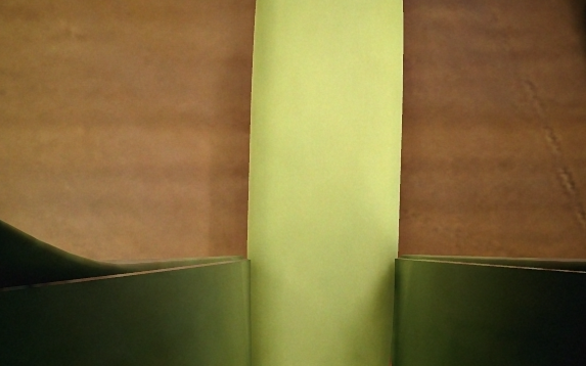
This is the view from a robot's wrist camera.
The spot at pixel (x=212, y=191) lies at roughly 5.0 inches from the camera.
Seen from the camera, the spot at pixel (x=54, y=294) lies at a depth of 1.0 inches.
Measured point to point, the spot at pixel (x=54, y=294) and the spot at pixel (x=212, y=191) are 4.0 inches apart.
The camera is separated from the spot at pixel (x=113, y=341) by 1.3 inches.
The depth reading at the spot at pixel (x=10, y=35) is 5.0 inches.
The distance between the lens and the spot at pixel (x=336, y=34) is 3.5 inches.
